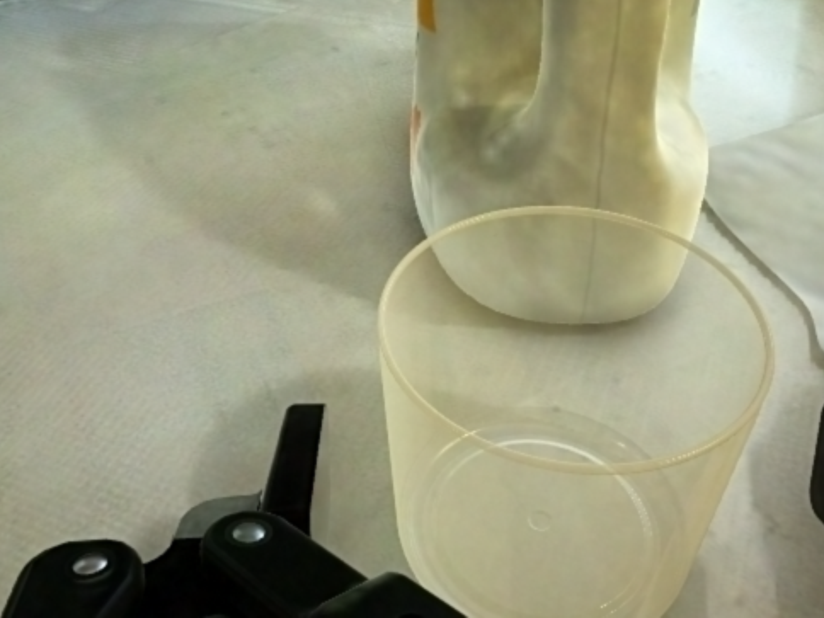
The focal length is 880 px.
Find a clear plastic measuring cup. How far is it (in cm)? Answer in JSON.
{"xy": [612, 414], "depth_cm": 19.8}
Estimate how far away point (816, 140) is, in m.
0.292
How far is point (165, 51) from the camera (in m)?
0.365
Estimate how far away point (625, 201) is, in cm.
19.9
